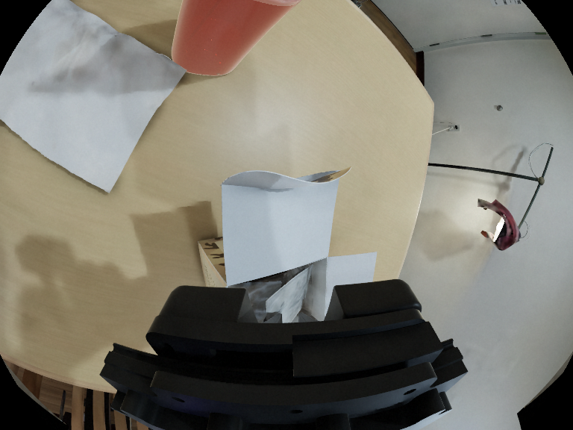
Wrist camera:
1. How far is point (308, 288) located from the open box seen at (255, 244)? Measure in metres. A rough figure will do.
0.09 metres
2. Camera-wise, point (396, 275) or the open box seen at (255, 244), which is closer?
the open box seen at (255, 244)
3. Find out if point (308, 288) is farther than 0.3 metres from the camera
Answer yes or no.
no
